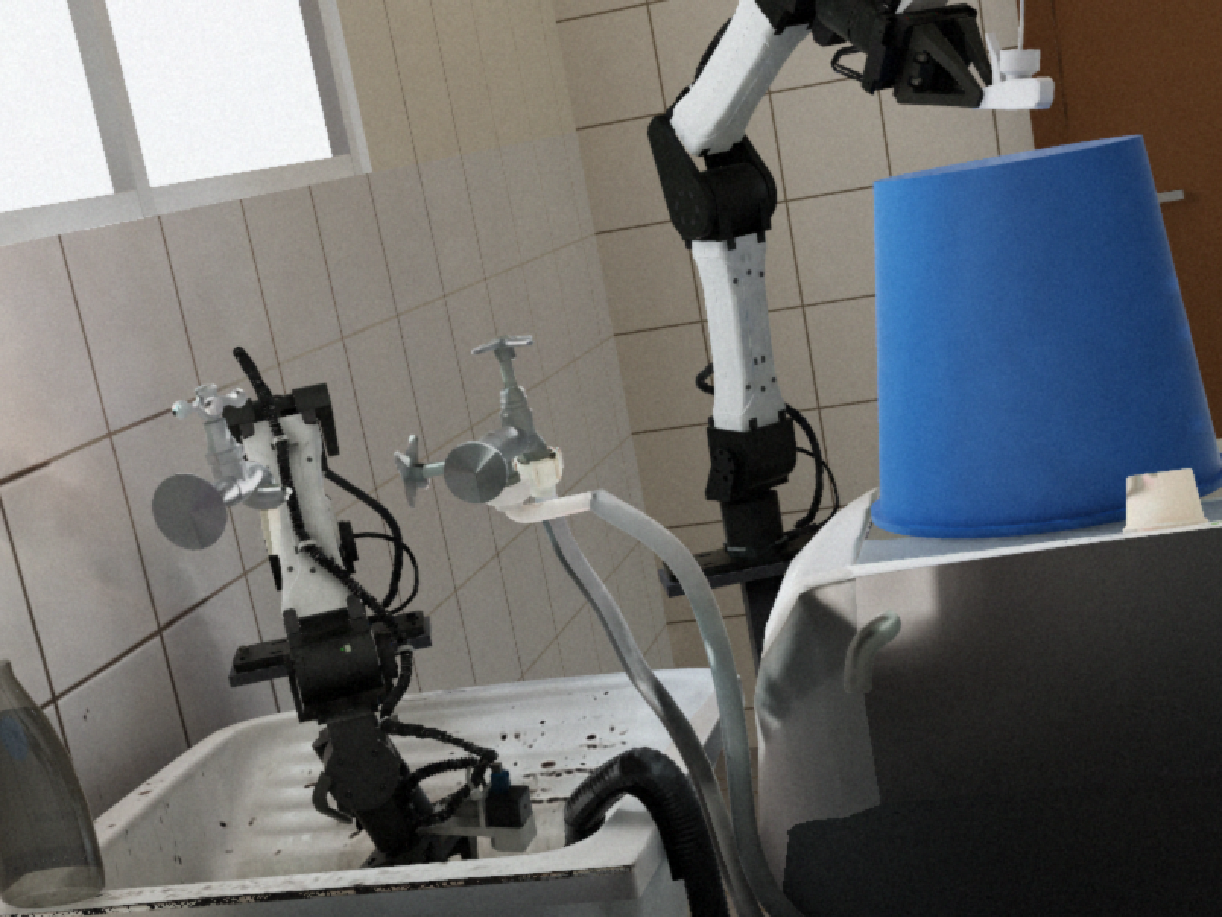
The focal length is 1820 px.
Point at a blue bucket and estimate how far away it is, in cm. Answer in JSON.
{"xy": [996, 432], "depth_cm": 137.3}
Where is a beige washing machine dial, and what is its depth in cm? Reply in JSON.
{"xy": [1154, 508], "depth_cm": 120.8}
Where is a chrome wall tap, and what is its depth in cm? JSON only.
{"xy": [181, 510], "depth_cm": 123.0}
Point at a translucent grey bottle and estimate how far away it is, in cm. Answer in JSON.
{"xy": [44, 843], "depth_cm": 134.3}
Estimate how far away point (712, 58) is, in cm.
172.5
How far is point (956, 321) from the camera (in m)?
1.375
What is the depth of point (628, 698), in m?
1.673
